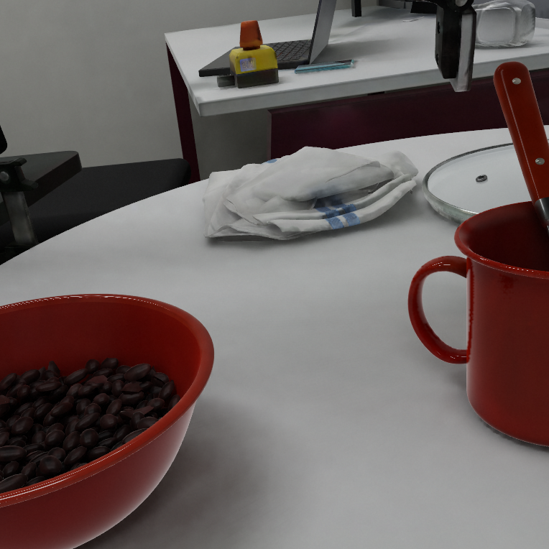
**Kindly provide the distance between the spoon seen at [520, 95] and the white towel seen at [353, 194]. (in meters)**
0.262 metres

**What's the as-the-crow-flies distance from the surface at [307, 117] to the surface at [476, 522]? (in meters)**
1.086 metres

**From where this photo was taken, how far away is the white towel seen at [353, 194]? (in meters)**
0.633 metres

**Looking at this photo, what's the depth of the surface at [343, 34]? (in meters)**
1.969 metres

